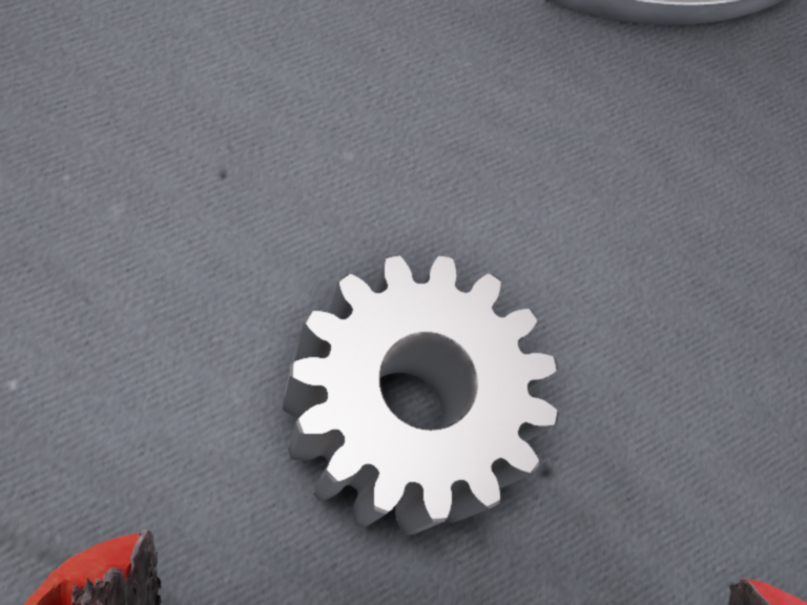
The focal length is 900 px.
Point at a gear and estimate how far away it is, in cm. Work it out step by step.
Location: (453, 328)
Edges: (288, 445), (518, 348)
Span in the image = sqrt((518 - 288)^2 + (445 - 348)^2) = 250 px
True span ≈ 3.9 cm
Distance = focal length * true span / span in the image = 900 * 3.9 / 250 = 14.0 cm
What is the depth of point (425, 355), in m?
0.152
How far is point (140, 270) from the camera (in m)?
0.163
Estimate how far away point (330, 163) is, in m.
0.176
